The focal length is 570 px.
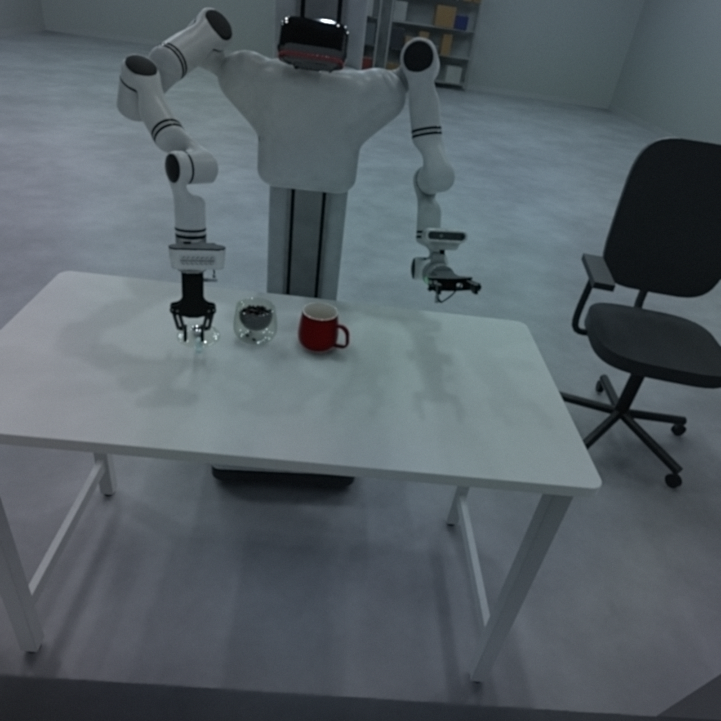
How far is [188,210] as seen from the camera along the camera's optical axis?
1.040 meters

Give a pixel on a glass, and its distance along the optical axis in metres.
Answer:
[258, 335], 1.232 metres

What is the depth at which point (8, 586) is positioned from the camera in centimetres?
122.2

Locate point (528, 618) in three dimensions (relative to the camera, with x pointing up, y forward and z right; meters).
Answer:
(-0.731, 1.618, 0.476)

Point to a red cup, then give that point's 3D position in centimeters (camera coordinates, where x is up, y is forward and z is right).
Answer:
(316, 317), at (9.7, 130.6, -10.0)

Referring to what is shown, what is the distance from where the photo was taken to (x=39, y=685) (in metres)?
1.316

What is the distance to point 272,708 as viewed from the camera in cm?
133.8

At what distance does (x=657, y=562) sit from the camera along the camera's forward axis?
184.7cm

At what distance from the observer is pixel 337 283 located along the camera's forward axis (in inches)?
65.69

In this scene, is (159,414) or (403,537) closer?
(159,414)

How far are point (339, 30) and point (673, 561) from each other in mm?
1834

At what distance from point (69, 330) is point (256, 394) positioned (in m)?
0.448

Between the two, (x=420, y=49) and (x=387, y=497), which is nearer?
(x=420, y=49)

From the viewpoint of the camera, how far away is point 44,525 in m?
1.671

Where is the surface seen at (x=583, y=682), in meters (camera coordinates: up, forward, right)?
(-0.836, 1.484, 0.580)

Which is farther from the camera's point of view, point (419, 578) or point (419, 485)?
point (419, 485)

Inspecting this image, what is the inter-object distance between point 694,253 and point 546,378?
128.5 cm

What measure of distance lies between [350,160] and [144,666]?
1307 millimetres

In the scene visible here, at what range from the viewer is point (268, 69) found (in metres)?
1.240
